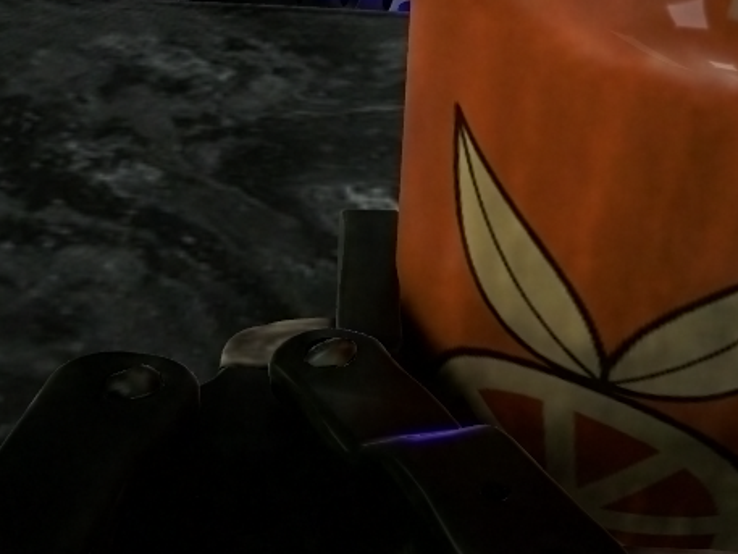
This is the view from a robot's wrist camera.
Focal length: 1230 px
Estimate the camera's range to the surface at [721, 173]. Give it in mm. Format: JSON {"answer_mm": 95}
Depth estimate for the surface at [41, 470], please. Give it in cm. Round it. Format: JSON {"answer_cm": 10}
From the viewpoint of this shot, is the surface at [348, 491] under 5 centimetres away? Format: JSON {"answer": false}
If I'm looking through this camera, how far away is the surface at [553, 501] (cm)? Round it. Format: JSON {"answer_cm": 9}
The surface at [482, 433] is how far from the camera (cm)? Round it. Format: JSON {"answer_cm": 10}
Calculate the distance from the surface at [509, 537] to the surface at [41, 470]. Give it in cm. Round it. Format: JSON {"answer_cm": 4}
